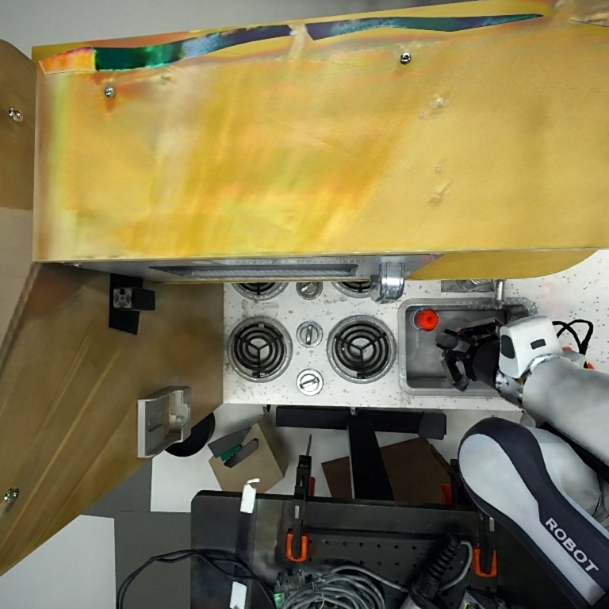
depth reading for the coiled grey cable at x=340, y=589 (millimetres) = 445
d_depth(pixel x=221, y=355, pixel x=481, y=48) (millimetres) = 436
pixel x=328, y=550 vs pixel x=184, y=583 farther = pixel x=184, y=583
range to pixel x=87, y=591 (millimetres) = 1278
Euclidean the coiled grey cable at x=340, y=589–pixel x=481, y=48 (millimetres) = 611
